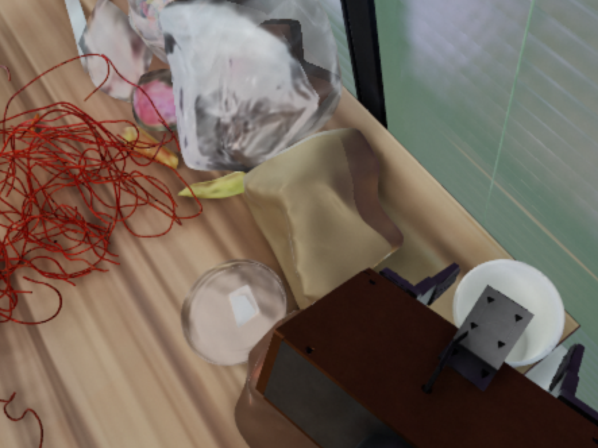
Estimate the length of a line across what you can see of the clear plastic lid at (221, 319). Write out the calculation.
Actual span: about 9.2 cm
Edge pixels: (194, 352), (268, 266)
Span in pixels = sqrt((268 - 194)^2 + (352 - 266)^2) = 113 px
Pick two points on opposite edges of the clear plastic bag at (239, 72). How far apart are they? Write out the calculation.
Actual span: about 15.3 cm
Edge pixels: (172, 83), (338, 56)
Span in pixels = sqrt((338 - 172)^2 + (83 - 56)^2) = 168 px
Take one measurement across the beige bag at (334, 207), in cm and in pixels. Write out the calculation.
Actual span: about 10.8 cm
Edge pixels: (268, 242), (377, 186)
Span in pixels = sqrt((377 - 268)^2 + (242 - 186)^2) = 123 px
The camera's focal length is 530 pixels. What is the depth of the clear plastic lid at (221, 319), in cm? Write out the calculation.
Distance = focal length * actual span / span in pixels = 530 * 9.2 / 113 = 43.2 cm
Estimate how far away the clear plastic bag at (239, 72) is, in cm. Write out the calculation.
Distance = focal length * actual span / span in pixels = 530 * 15.3 / 168 = 48.3 cm
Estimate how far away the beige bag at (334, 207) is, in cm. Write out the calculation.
Distance = focal length * actual span / span in pixels = 530 * 10.8 / 123 = 46.5 cm
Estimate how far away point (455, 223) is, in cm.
46.8
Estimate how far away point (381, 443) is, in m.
0.221
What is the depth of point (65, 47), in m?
0.612
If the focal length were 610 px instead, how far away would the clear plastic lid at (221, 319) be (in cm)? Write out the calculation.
Distance = focal length * actual span / span in pixels = 610 * 9.2 / 113 = 49.7 cm
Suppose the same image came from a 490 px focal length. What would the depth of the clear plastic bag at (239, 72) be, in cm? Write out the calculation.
Distance = focal length * actual span / span in pixels = 490 * 15.3 / 168 = 44.6 cm
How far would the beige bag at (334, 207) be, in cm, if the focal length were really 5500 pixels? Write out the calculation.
Distance = focal length * actual span / span in pixels = 5500 * 10.8 / 123 = 482.9 cm
